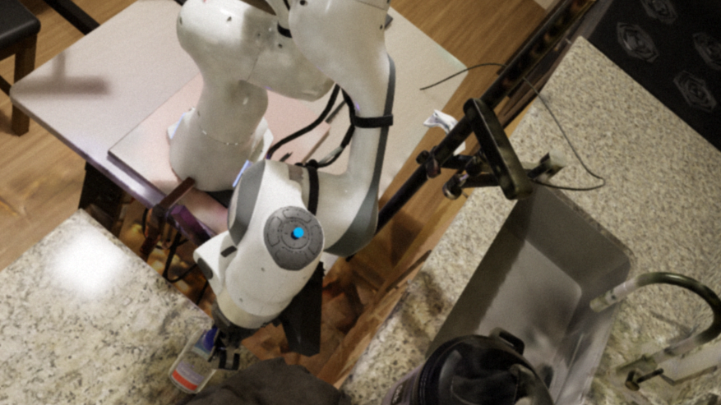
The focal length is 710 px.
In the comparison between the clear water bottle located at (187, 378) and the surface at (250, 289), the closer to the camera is the surface at (250, 289).
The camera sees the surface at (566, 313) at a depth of 1.9 m.
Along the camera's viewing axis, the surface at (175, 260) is 2.2 m out.
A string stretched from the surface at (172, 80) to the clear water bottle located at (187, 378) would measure 0.6 m.
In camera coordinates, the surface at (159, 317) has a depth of 1.2 m.
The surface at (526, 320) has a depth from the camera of 1.8 m.
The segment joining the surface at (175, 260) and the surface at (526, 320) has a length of 1.1 m.
